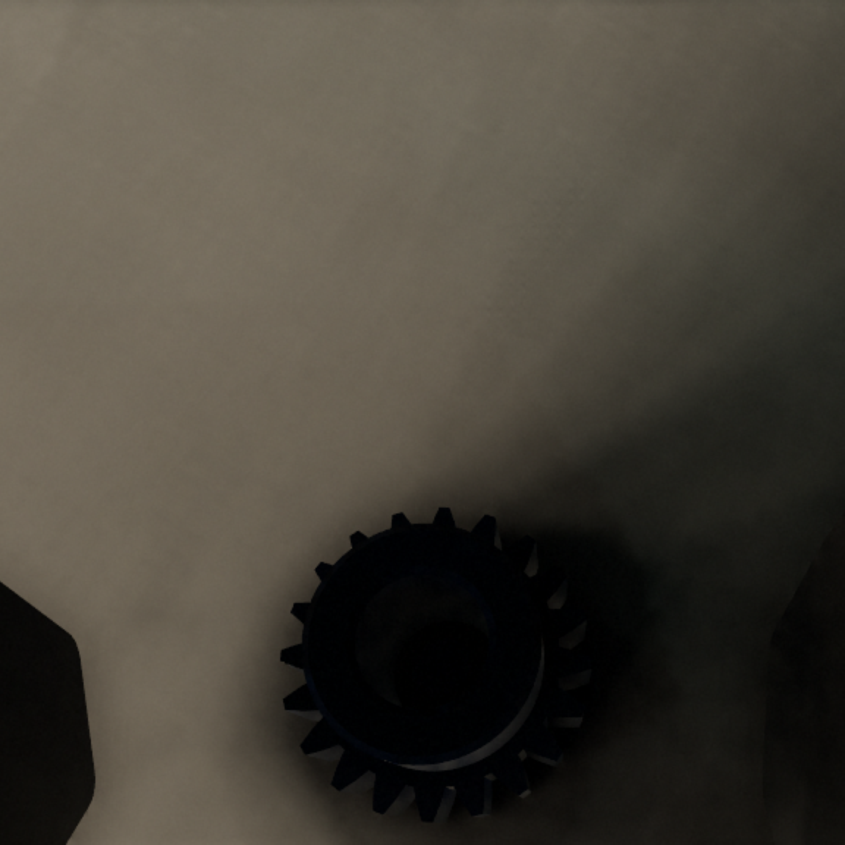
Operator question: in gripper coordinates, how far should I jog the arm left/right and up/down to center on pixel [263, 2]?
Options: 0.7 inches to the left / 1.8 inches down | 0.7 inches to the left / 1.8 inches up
0.7 inches to the left / 1.8 inches up
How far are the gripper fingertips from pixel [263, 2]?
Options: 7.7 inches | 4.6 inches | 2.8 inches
2.8 inches
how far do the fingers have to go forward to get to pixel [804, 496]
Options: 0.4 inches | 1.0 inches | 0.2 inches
1.0 inches
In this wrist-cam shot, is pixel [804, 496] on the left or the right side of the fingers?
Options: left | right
right
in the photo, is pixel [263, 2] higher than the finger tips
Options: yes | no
yes
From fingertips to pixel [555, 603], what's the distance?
0.6 inches
